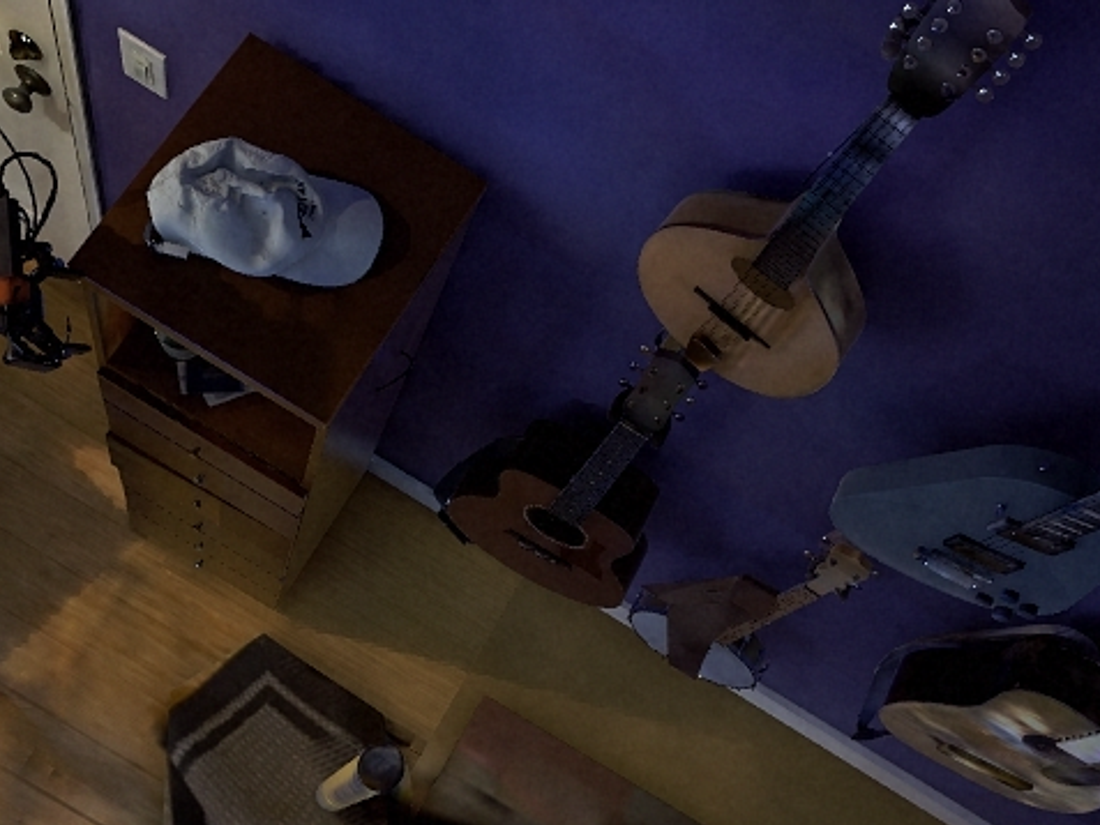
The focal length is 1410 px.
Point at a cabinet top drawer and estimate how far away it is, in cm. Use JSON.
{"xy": [155, 411], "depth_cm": 209.1}
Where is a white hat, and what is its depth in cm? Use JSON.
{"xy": [211, 206], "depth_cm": 167.6}
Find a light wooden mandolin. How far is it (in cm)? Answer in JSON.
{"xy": [741, 312], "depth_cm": 161.2}
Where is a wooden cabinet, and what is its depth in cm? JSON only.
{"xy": [294, 114], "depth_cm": 182.9}
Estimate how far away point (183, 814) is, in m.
2.942
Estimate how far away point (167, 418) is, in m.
2.091
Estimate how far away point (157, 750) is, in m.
2.988
